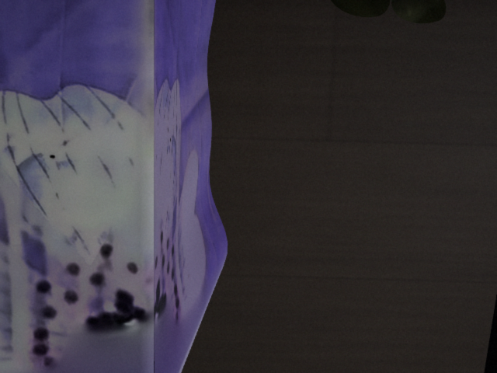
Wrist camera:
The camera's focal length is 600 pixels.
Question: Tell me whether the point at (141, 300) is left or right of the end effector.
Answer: left

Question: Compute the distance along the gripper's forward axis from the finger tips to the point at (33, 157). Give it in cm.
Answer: 16.7 cm

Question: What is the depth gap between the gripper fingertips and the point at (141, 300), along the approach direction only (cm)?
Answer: 16.4 cm

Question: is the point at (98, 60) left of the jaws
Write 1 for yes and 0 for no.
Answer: 1

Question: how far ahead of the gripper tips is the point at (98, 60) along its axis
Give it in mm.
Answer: 169 mm

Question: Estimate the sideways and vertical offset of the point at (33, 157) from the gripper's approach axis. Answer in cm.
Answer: left: 9.1 cm; down: 3.1 cm

